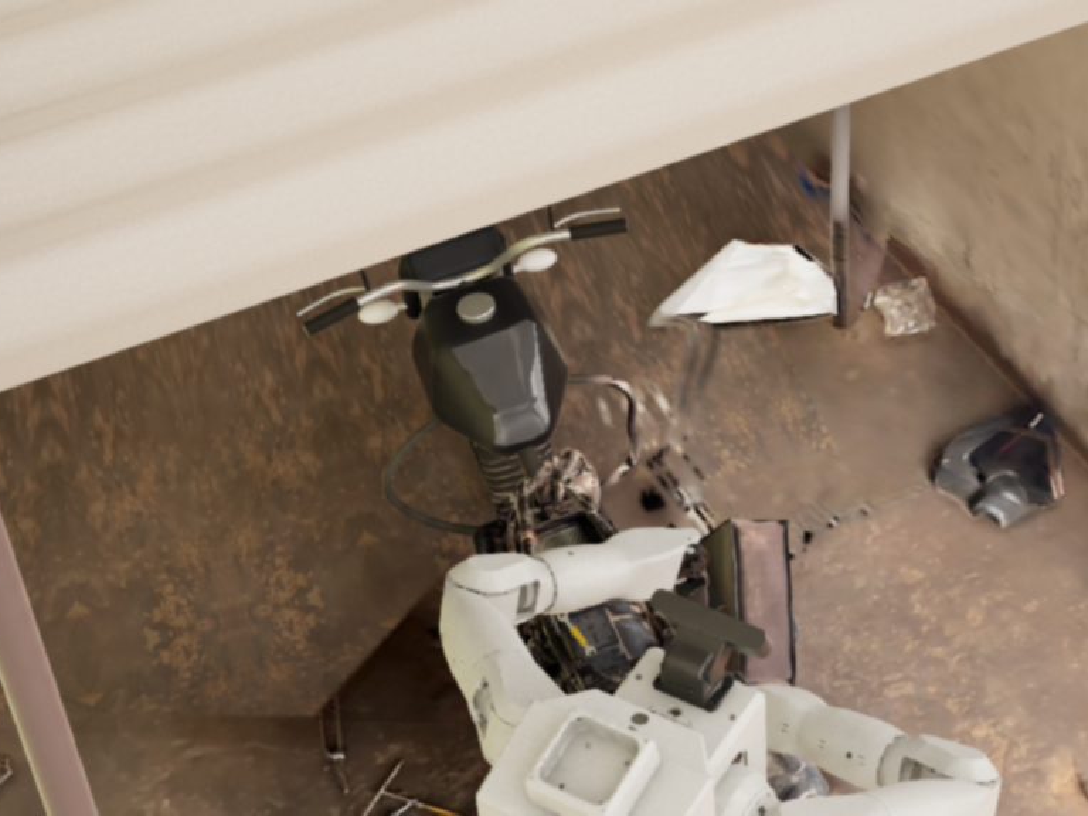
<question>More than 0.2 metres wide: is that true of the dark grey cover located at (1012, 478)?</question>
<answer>Yep</answer>
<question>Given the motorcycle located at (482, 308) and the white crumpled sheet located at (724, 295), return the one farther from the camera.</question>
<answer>That's the white crumpled sheet.</answer>
